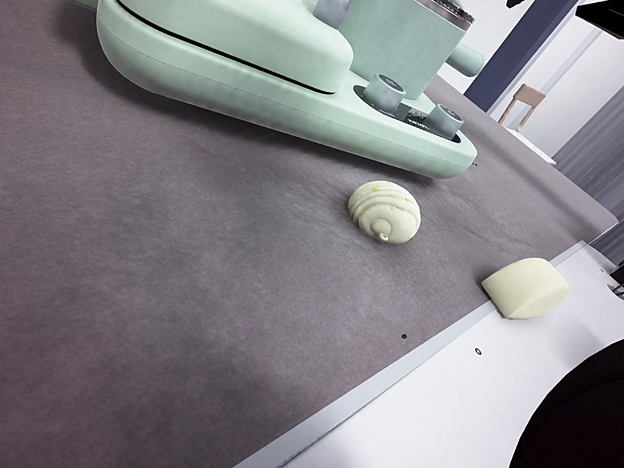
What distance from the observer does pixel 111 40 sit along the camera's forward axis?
0.786ft

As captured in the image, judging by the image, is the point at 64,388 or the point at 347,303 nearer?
the point at 64,388

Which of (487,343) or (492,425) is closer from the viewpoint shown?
(492,425)

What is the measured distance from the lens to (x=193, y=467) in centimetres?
13.5

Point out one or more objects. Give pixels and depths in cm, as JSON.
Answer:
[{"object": "plain cream bun", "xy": [517, 280], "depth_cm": 30.5}]

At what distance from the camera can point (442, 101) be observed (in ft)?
2.754

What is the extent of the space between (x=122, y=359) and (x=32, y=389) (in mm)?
28

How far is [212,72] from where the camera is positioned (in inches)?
10.06

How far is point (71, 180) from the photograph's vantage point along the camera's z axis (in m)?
0.199

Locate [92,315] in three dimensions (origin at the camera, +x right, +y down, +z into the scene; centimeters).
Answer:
(-8.6, 3.2, 15.5)

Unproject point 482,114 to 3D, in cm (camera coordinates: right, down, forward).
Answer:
(41.7, -29.0, 96.8)

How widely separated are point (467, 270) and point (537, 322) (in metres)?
0.071

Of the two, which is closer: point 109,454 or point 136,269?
point 109,454

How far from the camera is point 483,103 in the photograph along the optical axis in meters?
1.898

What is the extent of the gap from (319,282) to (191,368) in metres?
0.095

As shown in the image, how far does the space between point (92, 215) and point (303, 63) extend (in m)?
0.172

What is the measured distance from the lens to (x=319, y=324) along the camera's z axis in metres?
0.210

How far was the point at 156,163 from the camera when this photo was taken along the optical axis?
0.788ft
